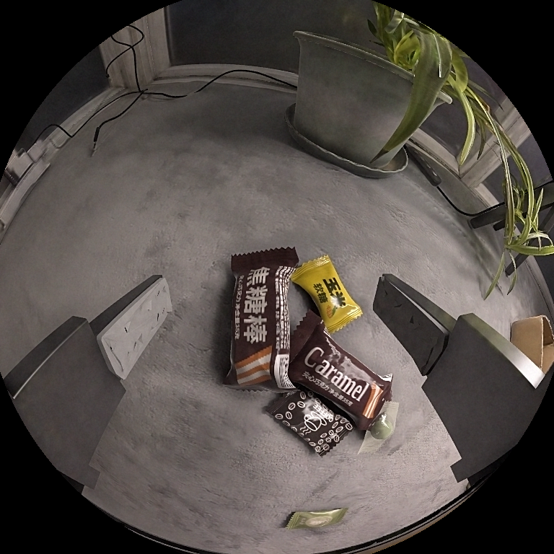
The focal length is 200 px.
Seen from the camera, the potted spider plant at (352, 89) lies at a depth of 9.7 cm.
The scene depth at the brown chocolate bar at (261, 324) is 9.5 cm.
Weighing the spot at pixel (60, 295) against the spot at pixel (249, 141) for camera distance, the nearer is the spot at pixel (60, 295).
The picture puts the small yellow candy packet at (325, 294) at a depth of 12.0 cm.
